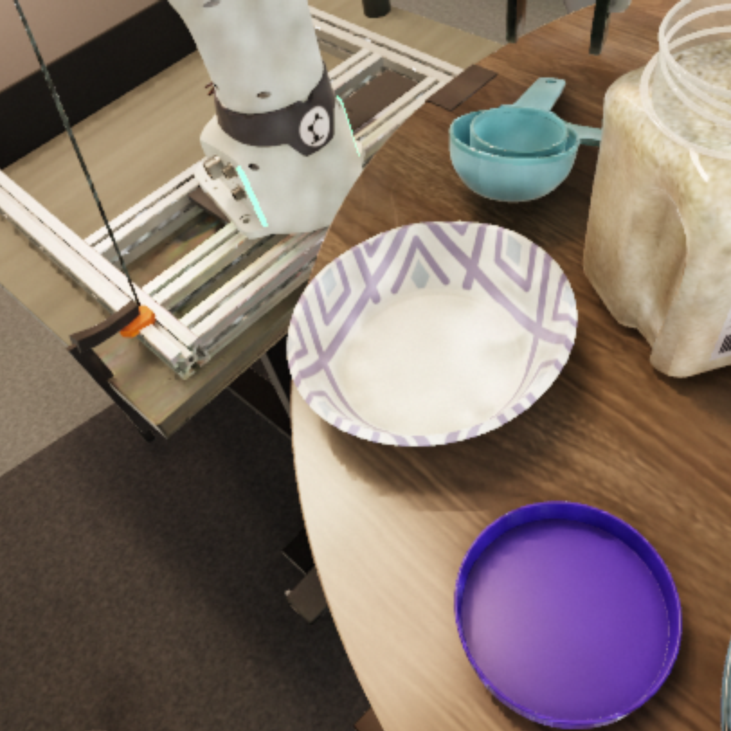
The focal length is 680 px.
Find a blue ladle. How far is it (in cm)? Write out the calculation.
Position in the image: (499, 177)
Opposite edges: (450, 150), (572, 166)
Apparent size = √((572 - 450)² + (166 - 150)²) = 123 px
Physical size ≈ 7.5 cm
Distance = focal length × physical size / apparent size = 680 × 7.5 / 123 = 41.5 cm
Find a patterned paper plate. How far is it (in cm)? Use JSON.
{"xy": [425, 296], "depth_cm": 41.0}
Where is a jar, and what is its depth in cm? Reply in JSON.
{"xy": [625, 279], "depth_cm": 35.2}
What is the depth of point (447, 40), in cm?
100.8
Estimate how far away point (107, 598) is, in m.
1.48
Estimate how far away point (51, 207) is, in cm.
90.2
